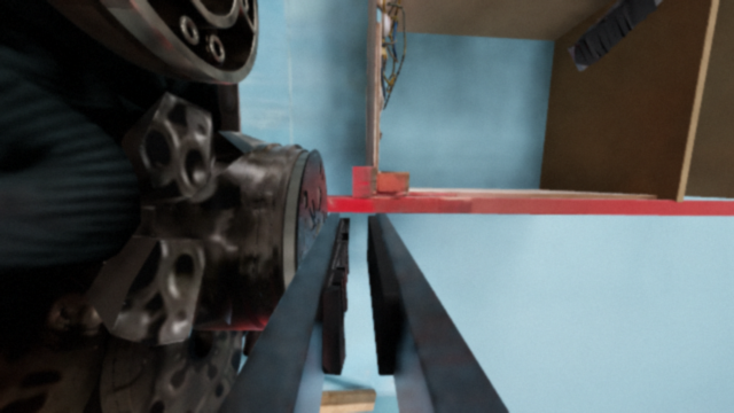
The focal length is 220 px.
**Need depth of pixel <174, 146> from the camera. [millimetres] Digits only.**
89

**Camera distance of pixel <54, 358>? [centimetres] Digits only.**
9.3

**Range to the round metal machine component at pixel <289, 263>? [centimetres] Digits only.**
10.2

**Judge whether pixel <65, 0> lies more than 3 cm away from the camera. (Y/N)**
Y

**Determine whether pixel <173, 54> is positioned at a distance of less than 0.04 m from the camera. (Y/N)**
N

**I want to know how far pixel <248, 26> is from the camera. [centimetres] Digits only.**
13.0

